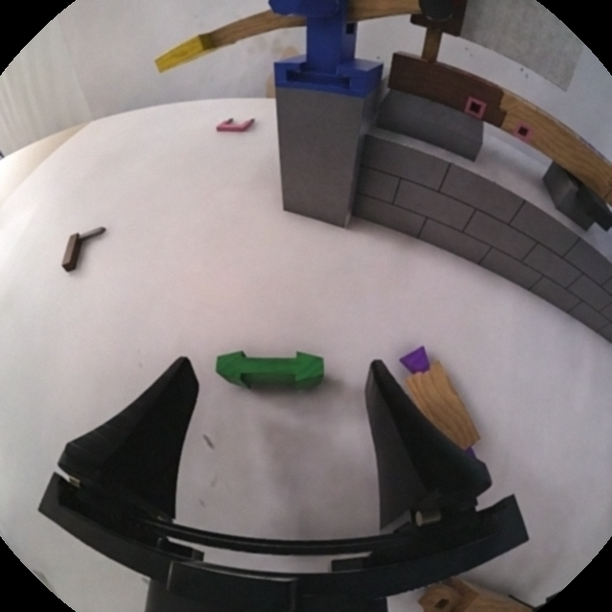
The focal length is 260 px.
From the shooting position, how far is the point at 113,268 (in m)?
0.185

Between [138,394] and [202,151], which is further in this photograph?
[202,151]

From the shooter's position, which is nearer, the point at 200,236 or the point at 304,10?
the point at 304,10

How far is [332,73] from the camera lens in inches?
4.16

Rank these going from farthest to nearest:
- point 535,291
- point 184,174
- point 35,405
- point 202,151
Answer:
point 202,151 → point 184,174 → point 535,291 → point 35,405

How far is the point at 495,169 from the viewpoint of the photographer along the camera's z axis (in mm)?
134

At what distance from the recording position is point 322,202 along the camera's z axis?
186 millimetres

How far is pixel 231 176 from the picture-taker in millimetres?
239

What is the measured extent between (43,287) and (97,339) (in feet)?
0.416

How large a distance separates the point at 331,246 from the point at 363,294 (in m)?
0.046

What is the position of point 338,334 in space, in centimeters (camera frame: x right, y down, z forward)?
(2.0, 1.7, 15.9)

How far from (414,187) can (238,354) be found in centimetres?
15.6

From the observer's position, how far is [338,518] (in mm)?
108

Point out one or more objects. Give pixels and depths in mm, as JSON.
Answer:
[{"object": "wooden beam", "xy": [547, 142], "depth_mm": 95}]

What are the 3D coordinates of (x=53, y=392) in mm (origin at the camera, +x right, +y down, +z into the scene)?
(-198, 68, 131)

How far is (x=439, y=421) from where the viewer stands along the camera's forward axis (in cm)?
12.3

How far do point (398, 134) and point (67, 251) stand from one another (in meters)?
0.305

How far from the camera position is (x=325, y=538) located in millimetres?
102
